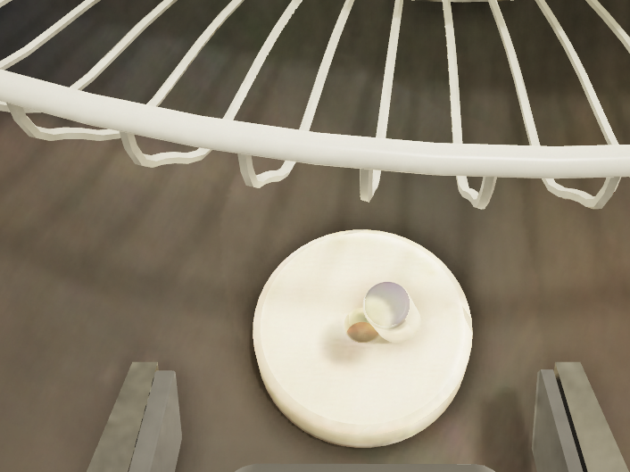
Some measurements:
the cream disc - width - 4.1 cm
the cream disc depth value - 17.9 cm
